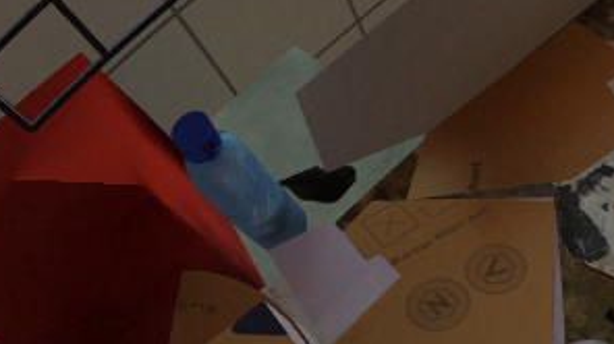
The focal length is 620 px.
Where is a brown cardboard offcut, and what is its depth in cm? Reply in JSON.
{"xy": [561, 125], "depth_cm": 55.4}
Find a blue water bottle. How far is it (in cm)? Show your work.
Position in the image: (245, 206)
Edges: (222, 215), (269, 173)
Size in pixels = √((269 - 222)² + (215 - 173)²) = 63 px
Real size ≈ 6.2 cm
Distance from the camera = focal length · real size / size in pixels = 620 · 6.2 / 63 = 61.0 cm
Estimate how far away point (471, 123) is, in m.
0.596
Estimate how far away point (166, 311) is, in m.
0.605
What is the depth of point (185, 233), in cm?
52.2
